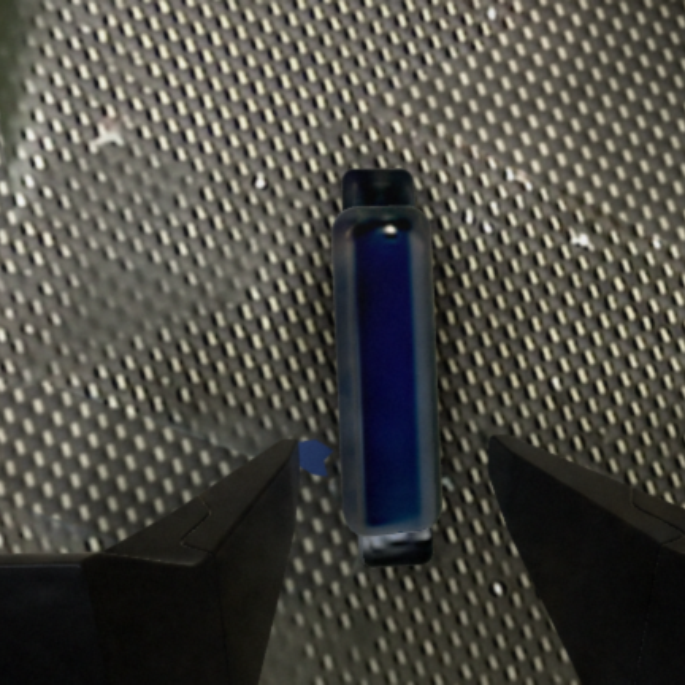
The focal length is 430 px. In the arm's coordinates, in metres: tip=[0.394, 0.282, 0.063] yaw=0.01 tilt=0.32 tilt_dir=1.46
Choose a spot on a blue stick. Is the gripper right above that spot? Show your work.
Blue stick: pixel (390, 482)
Spot straight below the gripper: (388, 451)
Offset right in the image ≈ 0.001 m
Offset up in the image ≈ -0.009 m
Image right, in the arm's axes = (cos(yaw), sin(yaw)) = (cos(0.01), sin(0.01)) = (1.000, 0.010)
Image up, in the arm's axes = (-sin(yaw), cos(yaw)) = (-0.010, 1.000)
Move = offset right × image right + offset up × image up = 0.001 × (1.000, 0.010) + (-0.009) × (-0.010, 1.000) = (0.001, -0.009) m
Target = tip + move = (0.394, 0.282) + (0.001, -0.009) = (0.395, 0.273) m
Length of the move = √(0.001² + (-0.009)²) = 0.009 m
Lined up (within 0.02 m)? 0.009 < 0.02, so yes
